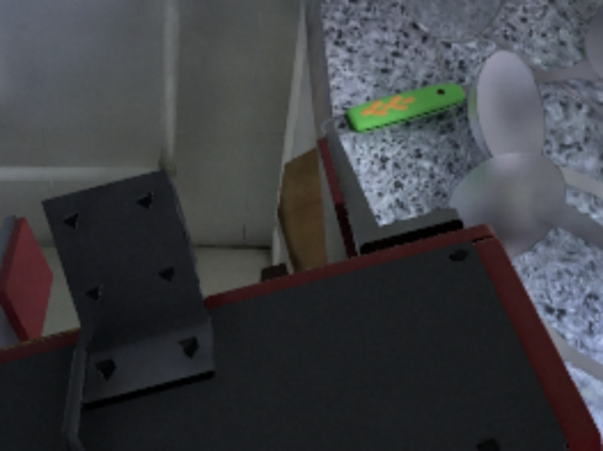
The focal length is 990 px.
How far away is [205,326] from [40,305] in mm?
101

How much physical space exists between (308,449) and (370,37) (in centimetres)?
70.3

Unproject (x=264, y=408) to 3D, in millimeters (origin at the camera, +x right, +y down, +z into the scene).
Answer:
(-7, 35, 191)

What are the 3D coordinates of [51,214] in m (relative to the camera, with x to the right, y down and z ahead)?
(-0.053, -0.002, 0.214)

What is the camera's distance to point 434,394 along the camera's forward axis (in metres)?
0.182

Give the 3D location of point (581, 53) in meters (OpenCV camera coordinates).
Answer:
(0.245, -0.150, 0.865)

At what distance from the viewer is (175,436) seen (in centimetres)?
19.0

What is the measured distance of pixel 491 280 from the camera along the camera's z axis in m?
0.207

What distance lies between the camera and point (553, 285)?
707mm

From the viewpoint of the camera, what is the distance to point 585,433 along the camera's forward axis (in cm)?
16.5

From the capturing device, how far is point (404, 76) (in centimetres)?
82.5

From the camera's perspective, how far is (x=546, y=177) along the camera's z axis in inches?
26.78

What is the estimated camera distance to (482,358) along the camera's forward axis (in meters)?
0.187

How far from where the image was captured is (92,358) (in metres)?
0.215
